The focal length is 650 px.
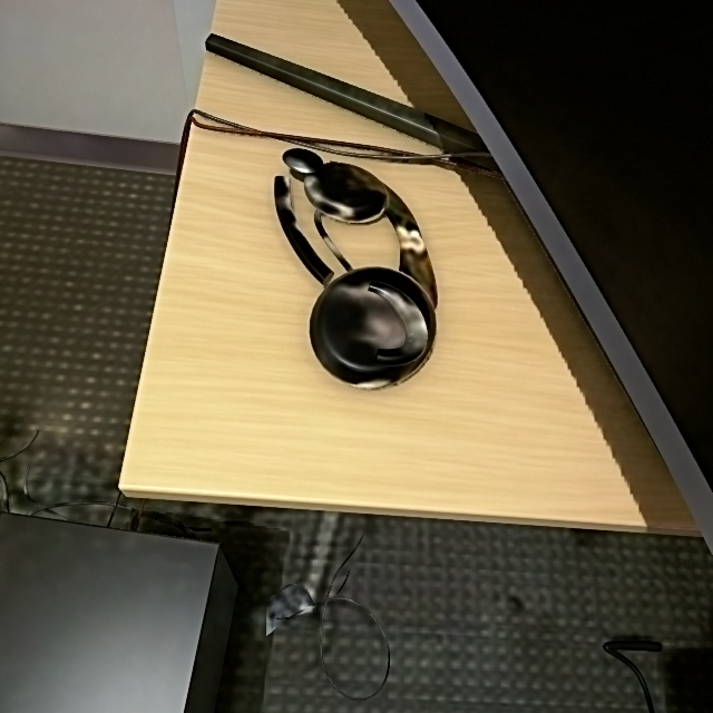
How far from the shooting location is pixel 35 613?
25.49 inches

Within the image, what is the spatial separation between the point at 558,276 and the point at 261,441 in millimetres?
269

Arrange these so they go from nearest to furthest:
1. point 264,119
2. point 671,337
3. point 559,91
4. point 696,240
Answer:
point 696,240 → point 671,337 → point 559,91 → point 264,119

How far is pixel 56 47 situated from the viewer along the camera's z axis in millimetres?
1166

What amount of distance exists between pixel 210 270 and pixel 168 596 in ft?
1.205

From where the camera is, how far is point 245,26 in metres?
0.597

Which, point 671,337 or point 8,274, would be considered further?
point 8,274

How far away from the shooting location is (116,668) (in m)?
0.636

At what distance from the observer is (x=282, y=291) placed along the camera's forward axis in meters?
0.487

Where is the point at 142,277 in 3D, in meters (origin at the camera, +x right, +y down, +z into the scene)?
(-0.436, -0.160, 1.332)

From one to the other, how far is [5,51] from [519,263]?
1.113 metres

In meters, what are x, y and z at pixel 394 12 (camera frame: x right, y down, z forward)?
(0.037, -0.330, 0.628)

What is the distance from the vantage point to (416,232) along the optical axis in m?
0.513

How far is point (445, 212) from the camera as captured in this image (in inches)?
21.10

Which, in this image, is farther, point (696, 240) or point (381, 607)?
point (381, 607)

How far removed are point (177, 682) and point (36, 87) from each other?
3.686 ft

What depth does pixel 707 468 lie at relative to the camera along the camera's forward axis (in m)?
0.309

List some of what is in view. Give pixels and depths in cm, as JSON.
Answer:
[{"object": "black glossy electronics", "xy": [362, 339], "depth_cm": 44.7}]
